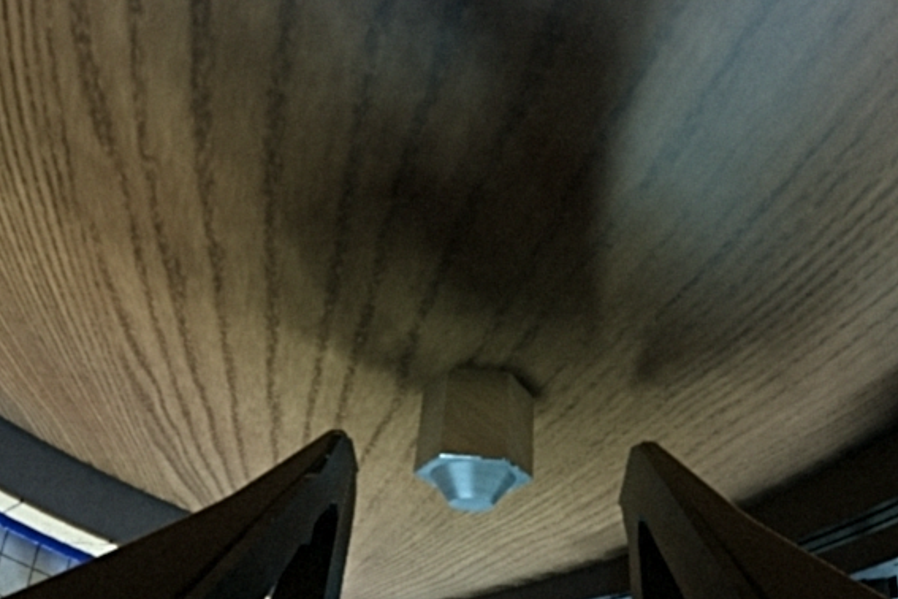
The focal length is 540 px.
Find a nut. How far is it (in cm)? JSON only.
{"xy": [487, 454], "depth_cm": 10.1}
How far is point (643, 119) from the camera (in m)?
0.065
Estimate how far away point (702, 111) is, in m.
0.063
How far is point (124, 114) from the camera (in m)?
0.067
